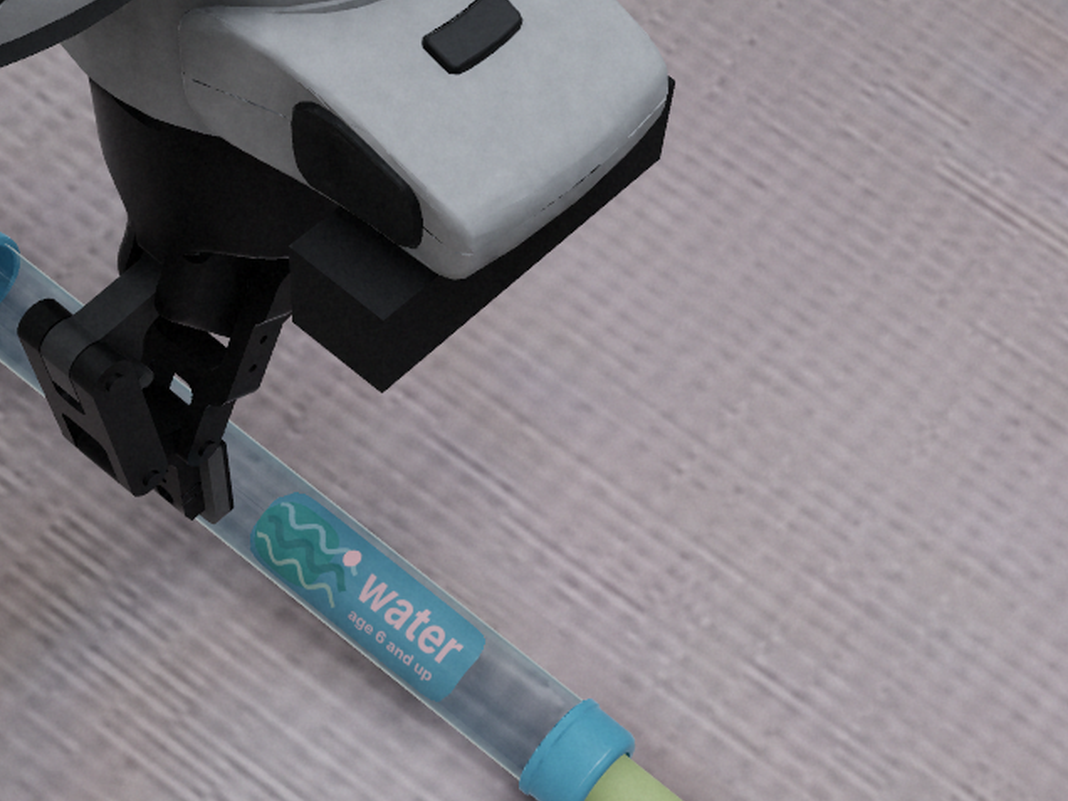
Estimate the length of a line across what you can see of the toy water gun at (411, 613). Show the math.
True span ≈ 3.0 cm
Endpoints: (373, 663), (435, 582)
Apparent span = √((435 − 373)² + (663 − 582)²) = 102 px
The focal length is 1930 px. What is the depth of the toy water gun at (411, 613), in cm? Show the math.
Depth = focal length × true span ÷ apparent span = 1930 × 3.0 ÷ 102 = 56.8 cm
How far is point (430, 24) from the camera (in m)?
0.367
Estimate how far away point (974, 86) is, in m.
0.762
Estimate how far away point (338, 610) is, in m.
0.579
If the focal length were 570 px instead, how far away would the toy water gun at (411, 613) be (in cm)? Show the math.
Depth = focal length × true span ÷ apparent span = 570 × 3.0 ÷ 102 = 16.8 cm
